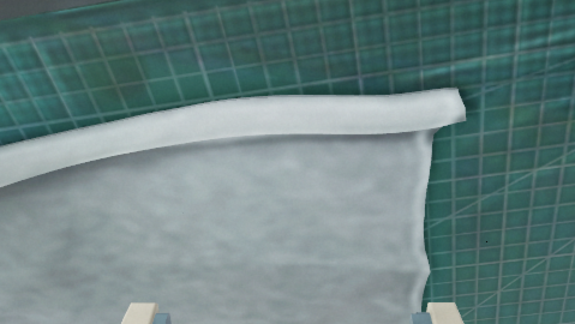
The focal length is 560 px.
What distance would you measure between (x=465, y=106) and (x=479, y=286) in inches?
3.88

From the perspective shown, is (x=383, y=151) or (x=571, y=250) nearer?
(x=383, y=151)

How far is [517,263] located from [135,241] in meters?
0.163

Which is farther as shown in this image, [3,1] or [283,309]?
[283,309]

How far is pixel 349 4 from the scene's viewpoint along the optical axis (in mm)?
170

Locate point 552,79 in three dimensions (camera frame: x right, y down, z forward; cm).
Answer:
(8.8, -2.7, 18.4)

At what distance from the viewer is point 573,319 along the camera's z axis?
0.264 m

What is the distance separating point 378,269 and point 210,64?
0.380 ft

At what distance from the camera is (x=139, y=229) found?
0.230 metres

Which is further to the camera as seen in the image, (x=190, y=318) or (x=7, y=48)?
(x=190, y=318)

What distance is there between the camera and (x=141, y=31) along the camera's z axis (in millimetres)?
177

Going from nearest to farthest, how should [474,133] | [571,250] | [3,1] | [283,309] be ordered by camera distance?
[3,1]
[474,133]
[571,250]
[283,309]

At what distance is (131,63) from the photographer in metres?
0.184

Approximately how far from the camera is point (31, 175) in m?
0.204

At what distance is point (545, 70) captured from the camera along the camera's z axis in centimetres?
18.1

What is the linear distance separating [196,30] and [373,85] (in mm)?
60

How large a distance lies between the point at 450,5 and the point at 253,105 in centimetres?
6.9

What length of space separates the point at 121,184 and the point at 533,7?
154mm

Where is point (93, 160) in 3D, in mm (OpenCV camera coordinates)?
(-68, -1, 200)

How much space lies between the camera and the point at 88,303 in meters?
0.255

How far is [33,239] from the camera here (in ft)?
0.746

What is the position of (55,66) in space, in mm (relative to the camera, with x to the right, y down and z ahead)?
(-75, -31, 186)

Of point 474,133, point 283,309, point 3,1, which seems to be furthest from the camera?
point 283,309
